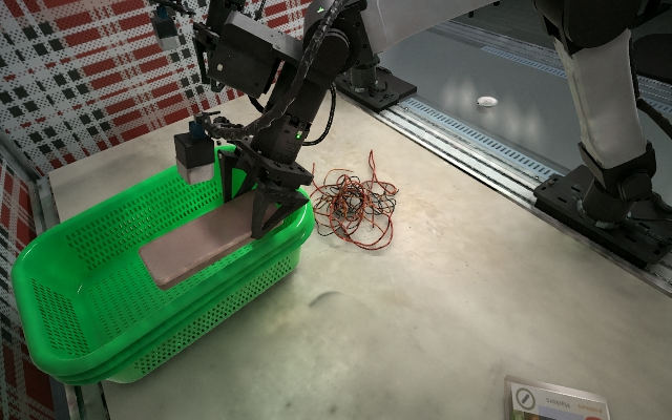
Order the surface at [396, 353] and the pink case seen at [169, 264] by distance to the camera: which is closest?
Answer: the pink case seen at [169, 264]
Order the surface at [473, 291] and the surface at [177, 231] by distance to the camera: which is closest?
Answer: the surface at [177, 231]
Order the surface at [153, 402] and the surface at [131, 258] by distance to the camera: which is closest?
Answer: the surface at [153, 402]
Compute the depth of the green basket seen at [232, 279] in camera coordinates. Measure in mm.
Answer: about 478 millimetres
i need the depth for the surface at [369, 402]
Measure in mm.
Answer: about 468 millimetres
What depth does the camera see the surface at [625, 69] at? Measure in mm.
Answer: about 414 millimetres
